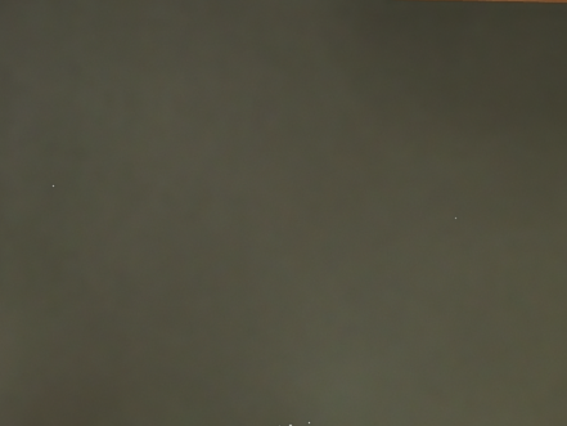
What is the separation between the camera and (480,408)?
139.7cm

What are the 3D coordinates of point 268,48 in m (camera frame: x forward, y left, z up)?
(1.164, 0.012, 0.135)

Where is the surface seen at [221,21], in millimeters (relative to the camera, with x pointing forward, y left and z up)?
(1141, 49, 153)

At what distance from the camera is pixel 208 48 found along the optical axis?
114.7 centimetres

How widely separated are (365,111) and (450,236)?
160mm

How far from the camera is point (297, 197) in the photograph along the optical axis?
4.035ft

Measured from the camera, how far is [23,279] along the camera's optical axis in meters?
1.18

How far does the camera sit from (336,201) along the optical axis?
4.082ft

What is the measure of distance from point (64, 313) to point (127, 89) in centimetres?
20.1

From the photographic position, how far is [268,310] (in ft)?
4.16

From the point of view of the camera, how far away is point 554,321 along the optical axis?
1.38 m

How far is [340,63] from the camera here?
1191 mm

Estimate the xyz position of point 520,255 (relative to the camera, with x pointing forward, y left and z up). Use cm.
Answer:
(133.6, -22.5, -4.1)

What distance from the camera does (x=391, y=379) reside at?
1345 mm

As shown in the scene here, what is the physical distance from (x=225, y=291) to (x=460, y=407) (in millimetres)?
294

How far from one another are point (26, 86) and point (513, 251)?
48.9cm
